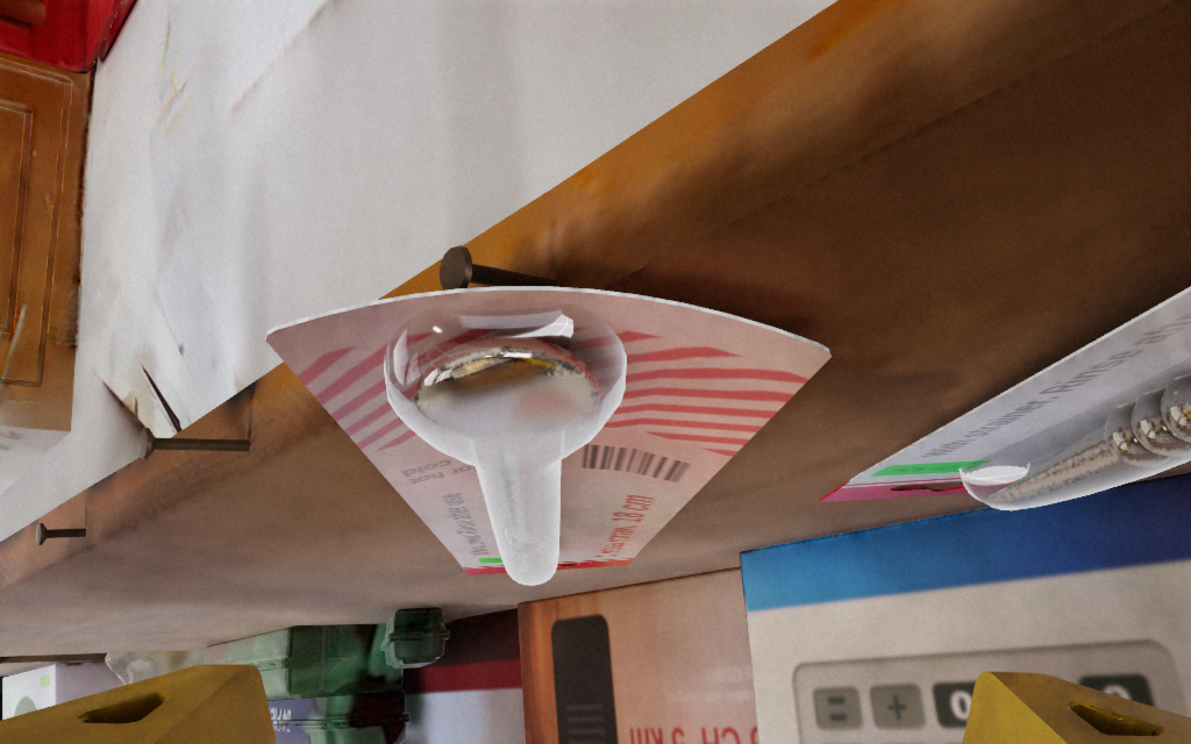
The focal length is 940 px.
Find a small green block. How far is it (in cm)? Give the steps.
Location: (427, 629)
Edges: (385, 639), (449, 636)
Span in pixels = √((449 - 385)² + (639 - 636)²) = 64 px
Actual span ≈ 3.0 cm
Depth = focal length · actual span / span in pixels = 940 · 3.0 / 64 = 44.1 cm
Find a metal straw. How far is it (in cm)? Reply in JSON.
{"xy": [501, 391], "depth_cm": 9.8}
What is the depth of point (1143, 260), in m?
0.099
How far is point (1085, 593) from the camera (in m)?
0.231
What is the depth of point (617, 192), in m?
0.111
